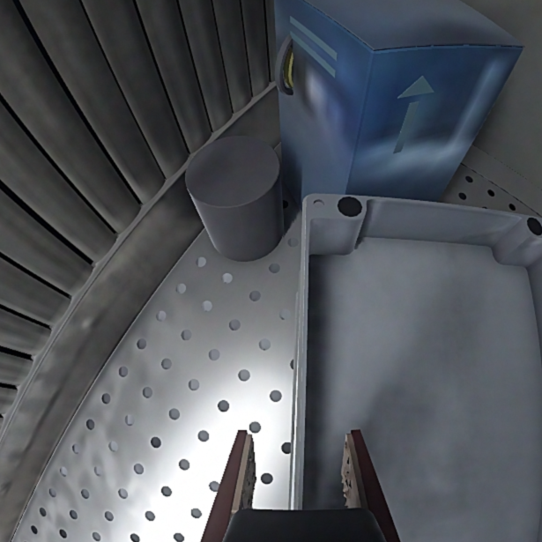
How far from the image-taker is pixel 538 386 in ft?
0.490

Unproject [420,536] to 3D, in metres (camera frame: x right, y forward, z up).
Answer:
(0.078, 0.125, -0.142)

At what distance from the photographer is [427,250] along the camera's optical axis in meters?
0.190

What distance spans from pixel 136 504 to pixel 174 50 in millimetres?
391

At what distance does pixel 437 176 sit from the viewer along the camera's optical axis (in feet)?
0.849

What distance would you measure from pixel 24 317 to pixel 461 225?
0.996 feet

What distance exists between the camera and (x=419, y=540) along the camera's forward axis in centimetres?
12.4

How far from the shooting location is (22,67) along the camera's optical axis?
116 mm

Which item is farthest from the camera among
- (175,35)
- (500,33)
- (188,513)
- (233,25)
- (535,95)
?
(535,95)

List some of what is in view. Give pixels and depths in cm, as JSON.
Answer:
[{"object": "blue box", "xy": [412, 101], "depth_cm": 16.2}]

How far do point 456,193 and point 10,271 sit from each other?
1.484 ft

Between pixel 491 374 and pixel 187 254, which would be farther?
pixel 187 254

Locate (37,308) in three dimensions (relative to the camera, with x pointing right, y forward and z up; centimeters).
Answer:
(-17.5, 20.7, -2.4)

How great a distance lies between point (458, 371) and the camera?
0.160 metres

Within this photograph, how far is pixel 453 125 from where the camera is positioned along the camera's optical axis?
0.643 ft

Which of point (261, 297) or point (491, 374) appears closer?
point (491, 374)

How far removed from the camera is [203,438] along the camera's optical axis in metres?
0.278

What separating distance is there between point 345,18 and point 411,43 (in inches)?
1.47
